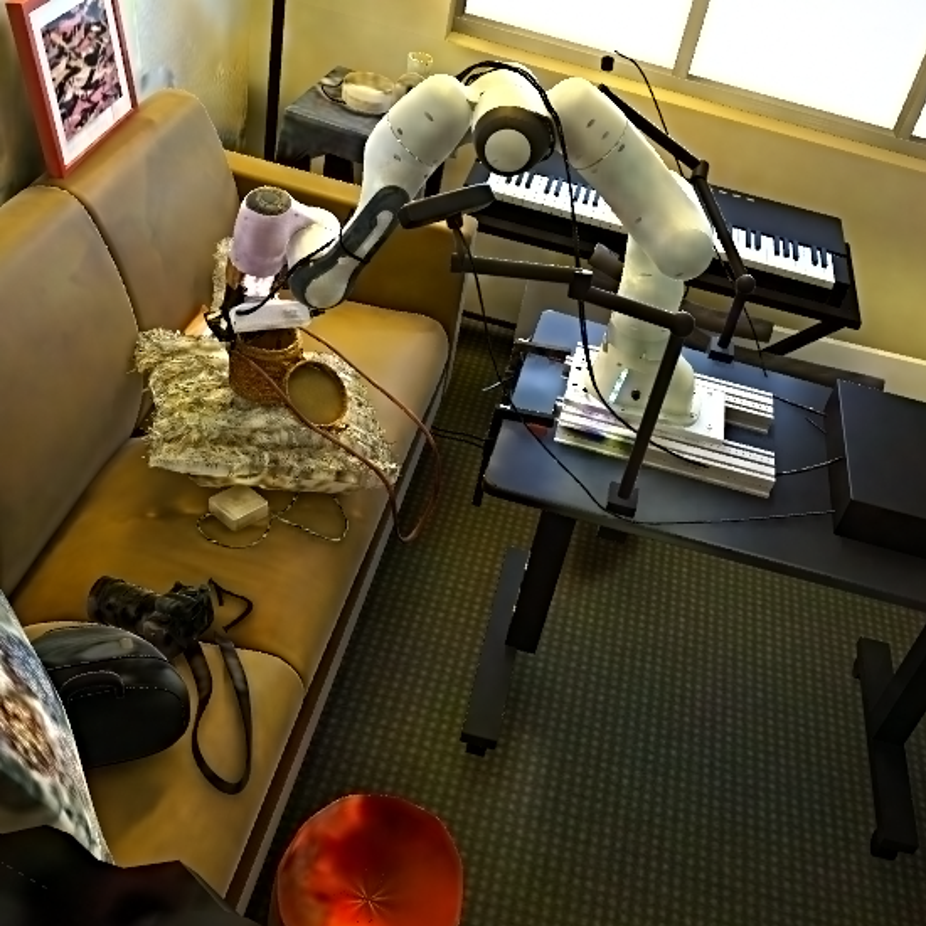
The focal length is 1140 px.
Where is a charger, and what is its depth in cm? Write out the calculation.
Position in the image: (243, 504)
Opposite edges: (217, 517), (260, 495)
Size in pixels = sqrt((260 - 217)^2 + (517 - 495)^2) = 48 px
Physical size: about 8.8 cm
Depth = focal length * physical size / size in pixels = 1140 * 8.8 / 48 = 209.0 cm
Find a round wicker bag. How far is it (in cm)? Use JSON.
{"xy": [268, 369], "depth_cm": 205.9}
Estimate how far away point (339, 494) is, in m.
2.21
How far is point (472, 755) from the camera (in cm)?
238.1
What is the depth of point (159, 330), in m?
2.28
